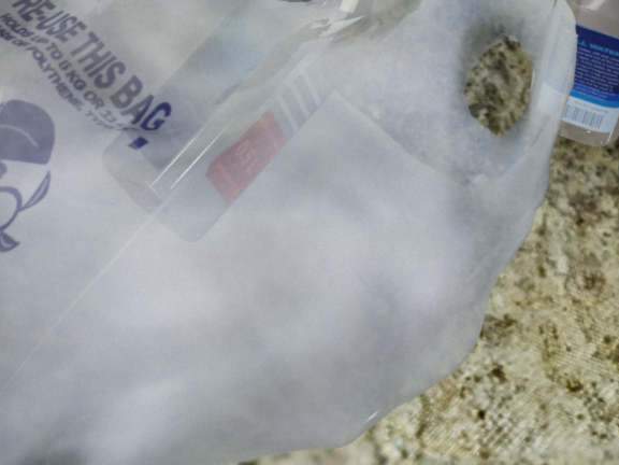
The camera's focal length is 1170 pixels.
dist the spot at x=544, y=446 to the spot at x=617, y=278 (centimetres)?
11.6 cm.

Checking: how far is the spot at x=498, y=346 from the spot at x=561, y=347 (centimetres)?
3.7 cm.

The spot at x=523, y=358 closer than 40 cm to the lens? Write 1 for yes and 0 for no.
0

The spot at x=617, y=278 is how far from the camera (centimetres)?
70.7 cm.

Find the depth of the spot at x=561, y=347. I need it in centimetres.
68.8 cm.

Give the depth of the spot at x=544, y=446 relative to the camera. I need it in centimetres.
66.3 cm.

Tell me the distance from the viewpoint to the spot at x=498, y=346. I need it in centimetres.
69.0 cm.

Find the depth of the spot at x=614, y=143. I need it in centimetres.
74.7 cm.

